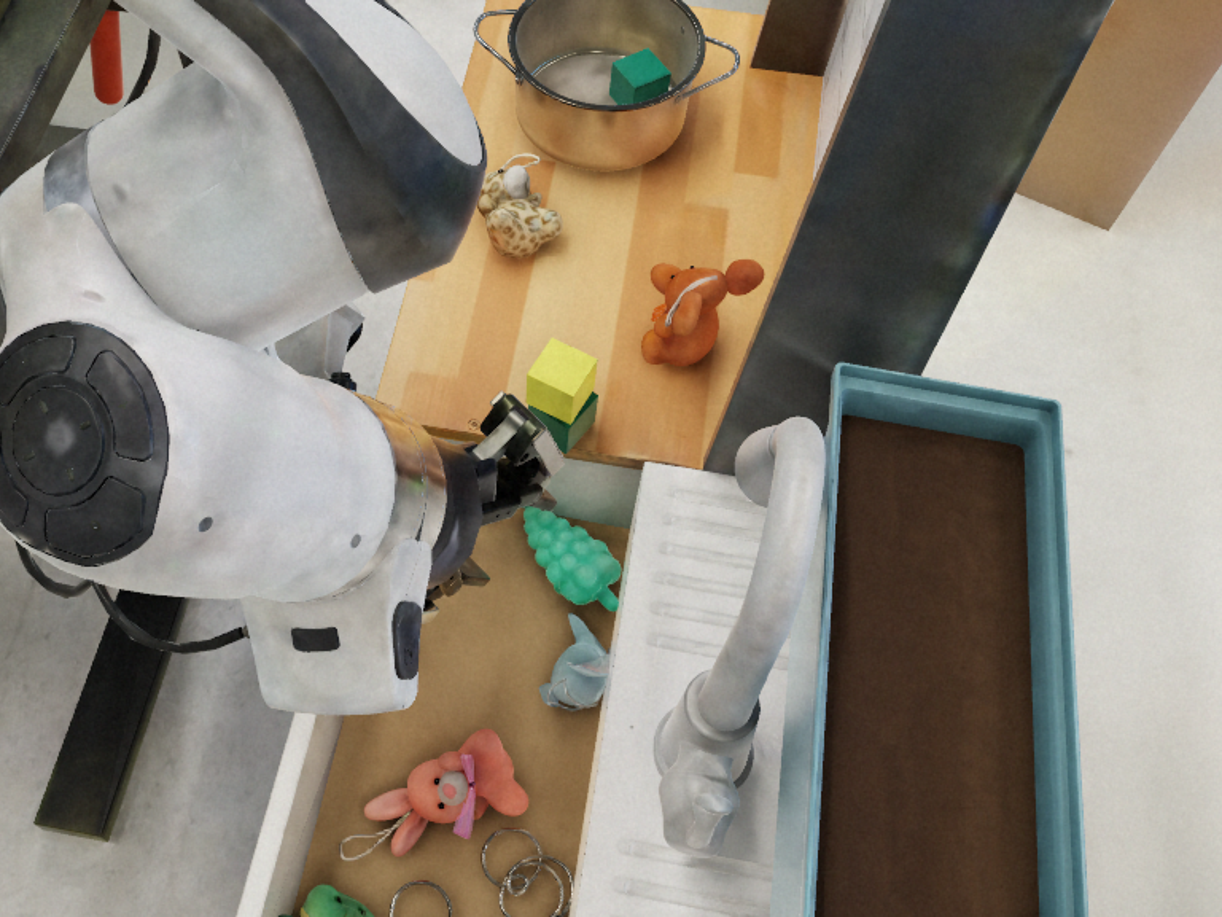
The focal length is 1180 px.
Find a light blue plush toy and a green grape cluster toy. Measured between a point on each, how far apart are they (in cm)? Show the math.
Light blue plush toy: at (587, 661), depth ≈ 70.1 cm
Green grape cluster toy: at (584, 583), depth ≈ 72.0 cm
Offset across the image ≈ 4.4 cm
Depth offset = 72.0 − 70.1 = 1.9 cm
Distance = √(offset across the image² + depth offset²) = √(4.4² + 1.9²) = 4.8 cm
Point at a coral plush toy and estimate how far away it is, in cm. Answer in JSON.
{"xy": [443, 779], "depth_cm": 64.9}
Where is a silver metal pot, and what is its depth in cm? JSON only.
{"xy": [565, 93], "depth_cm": 83.4}
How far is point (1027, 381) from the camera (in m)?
1.416
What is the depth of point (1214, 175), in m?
1.589
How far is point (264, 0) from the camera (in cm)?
33.3
